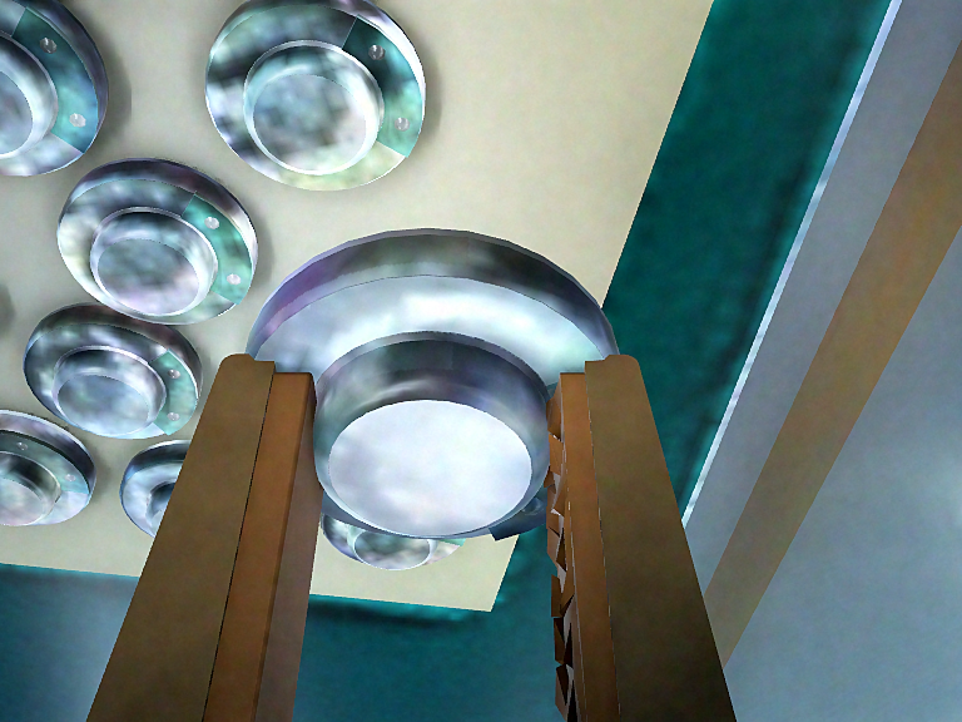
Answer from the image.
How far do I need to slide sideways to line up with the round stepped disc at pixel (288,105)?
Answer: left 0.9 inches
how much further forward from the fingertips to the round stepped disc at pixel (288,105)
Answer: 3.0 inches
